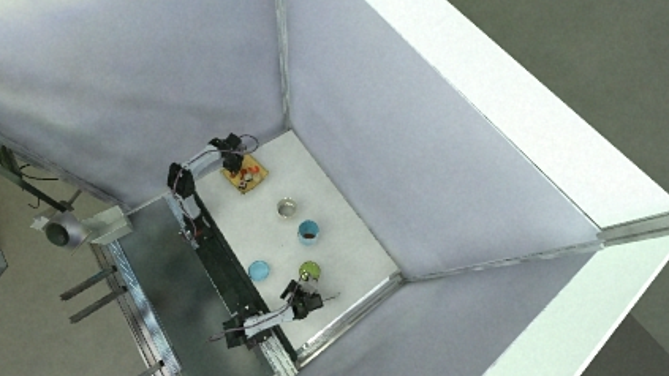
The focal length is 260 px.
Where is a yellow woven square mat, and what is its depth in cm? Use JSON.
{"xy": [226, 174], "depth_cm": 153.7}
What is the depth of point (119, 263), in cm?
133.0
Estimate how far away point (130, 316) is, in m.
1.264
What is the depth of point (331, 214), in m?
1.536
